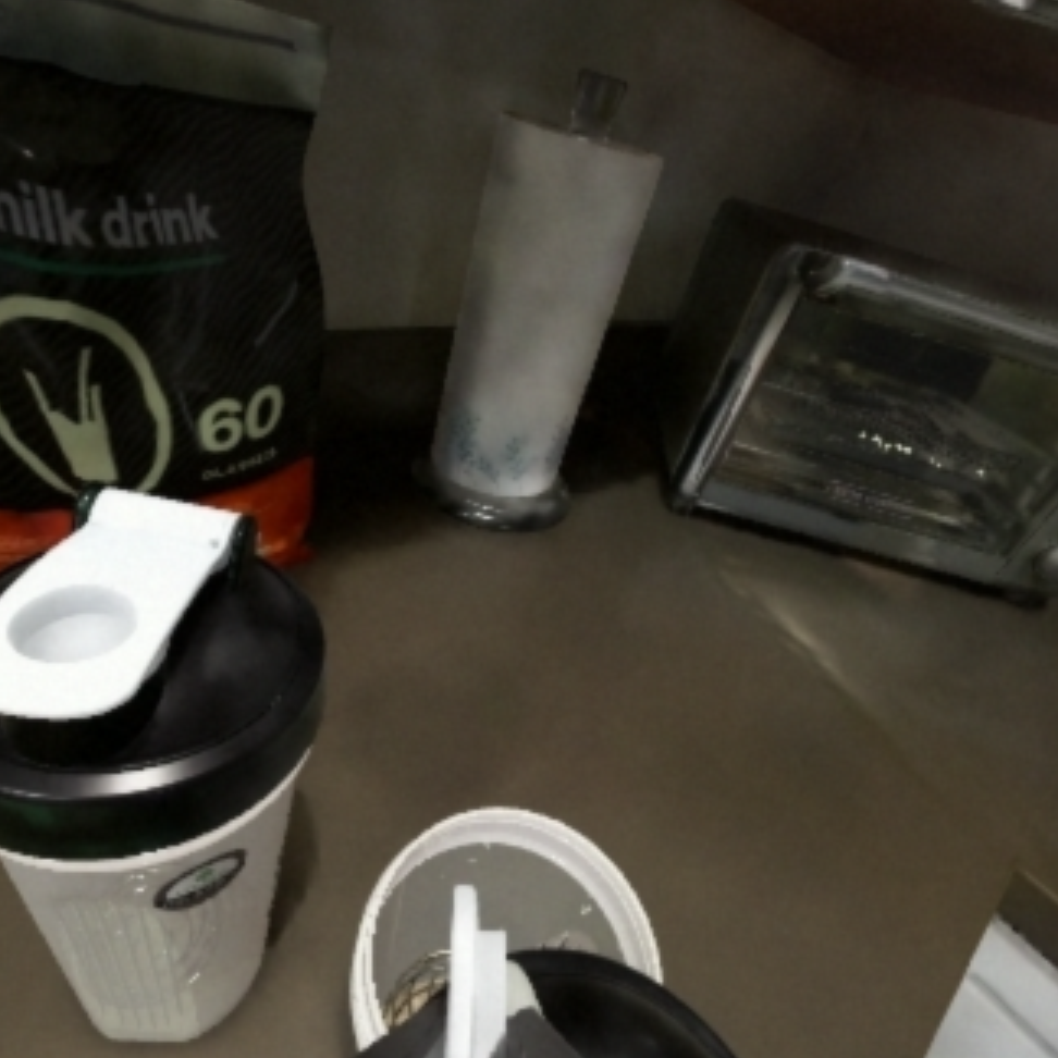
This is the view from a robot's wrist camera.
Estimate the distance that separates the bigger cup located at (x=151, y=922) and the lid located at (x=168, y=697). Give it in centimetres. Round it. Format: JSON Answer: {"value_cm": 8}
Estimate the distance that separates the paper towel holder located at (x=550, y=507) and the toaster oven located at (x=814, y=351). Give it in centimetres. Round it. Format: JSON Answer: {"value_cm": 27}
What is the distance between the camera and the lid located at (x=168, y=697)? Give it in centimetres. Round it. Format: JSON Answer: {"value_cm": 15}
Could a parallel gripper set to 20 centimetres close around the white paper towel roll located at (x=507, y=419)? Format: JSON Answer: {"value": true}
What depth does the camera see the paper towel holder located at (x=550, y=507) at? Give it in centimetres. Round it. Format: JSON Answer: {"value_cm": 62}
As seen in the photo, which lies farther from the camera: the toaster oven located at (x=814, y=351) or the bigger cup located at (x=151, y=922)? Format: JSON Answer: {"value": "toaster oven"}
